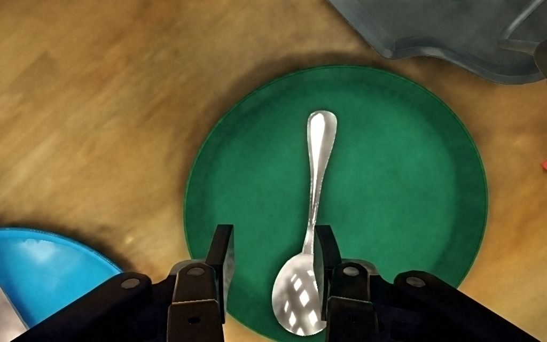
Input: Range to the silver spoon at column 290, row 291?
Output: 9.9 inches
Input: the camera and point column 95, row 321 more than 5 inches apart?
Output: No
Input: What is the true 3D distance from point column 180, row 292 to point column 95, row 321?
Output: 0.8 inches
Input: Which is closer: point column 327, row 280, point column 265, row 115?
Output: Point column 327, row 280
